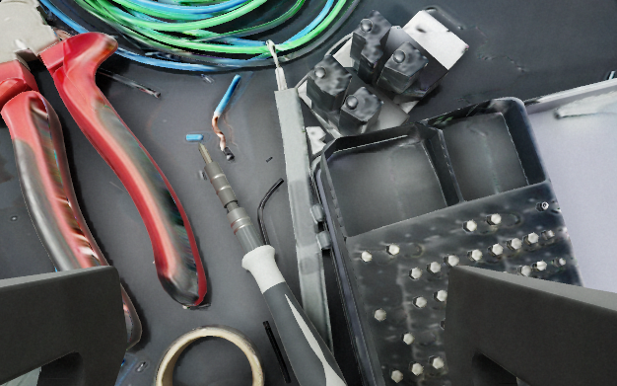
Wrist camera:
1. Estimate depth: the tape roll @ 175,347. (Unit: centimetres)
21.5 centimetres
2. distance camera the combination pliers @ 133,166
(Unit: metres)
0.224 metres
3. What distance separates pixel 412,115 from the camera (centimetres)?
25.8 centimetres
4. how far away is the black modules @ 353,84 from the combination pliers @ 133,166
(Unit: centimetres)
10.4 centimetres
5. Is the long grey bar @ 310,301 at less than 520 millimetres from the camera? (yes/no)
yes
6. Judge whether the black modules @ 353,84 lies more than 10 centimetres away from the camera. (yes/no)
yes
